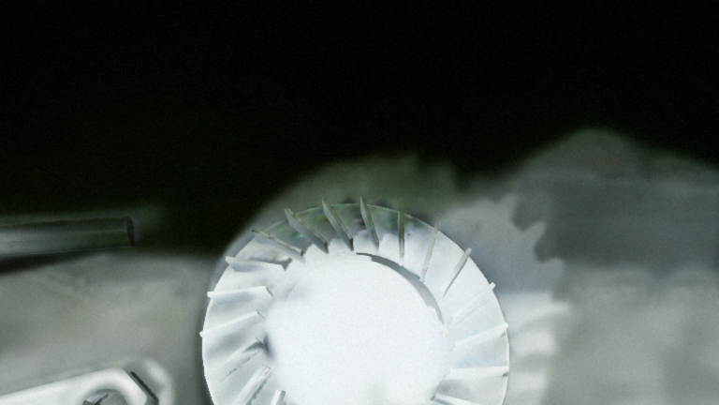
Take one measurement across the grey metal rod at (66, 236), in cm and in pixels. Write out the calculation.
Real size ≈ 1.2 cm
Edge pixels: (65, 220), (67, 251)
Size in pixels = √((67 − 65)² + (251 − 220)²) = 31 px
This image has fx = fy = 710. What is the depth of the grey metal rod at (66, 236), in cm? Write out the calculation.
Distance = focal length × real size ÷ size in pixels = 710 × 1.2 ÷ 31 = 27.5 cm
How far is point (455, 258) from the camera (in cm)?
28.0
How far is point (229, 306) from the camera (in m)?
0.27
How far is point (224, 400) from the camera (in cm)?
25.8
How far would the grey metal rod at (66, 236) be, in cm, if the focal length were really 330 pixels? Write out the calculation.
Distance = focal length × real size ÷ size in pixels = 330 × 1.2 ÷ 31 = 12.8 cm
